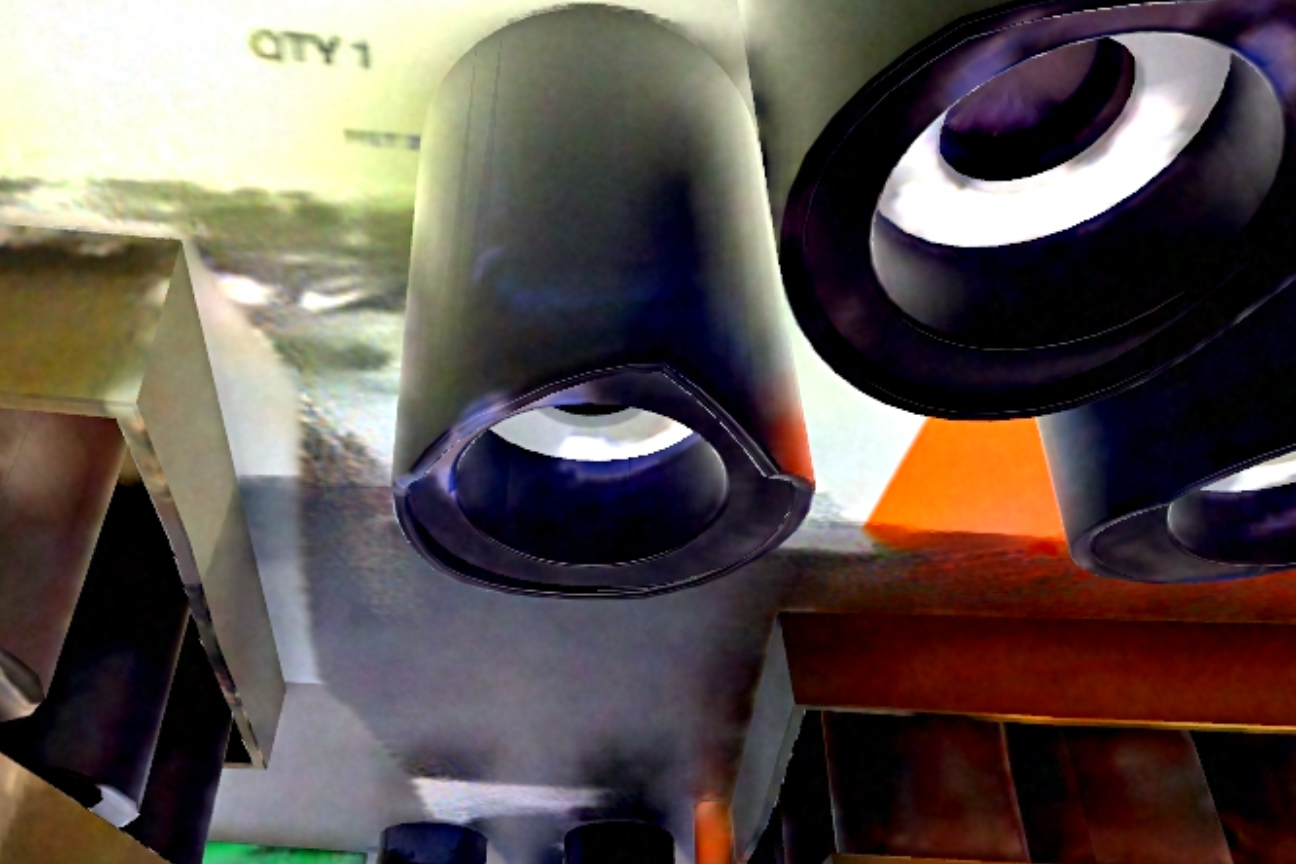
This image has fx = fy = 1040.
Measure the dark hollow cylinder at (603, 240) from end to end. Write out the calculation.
Physical span ≈ 14.2 cm
Edges: (603, 9), (603, 600)
Apparent span = 600 - 9 = 591 px
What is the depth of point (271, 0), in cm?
25.5
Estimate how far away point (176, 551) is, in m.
0.356
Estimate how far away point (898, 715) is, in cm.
48.0
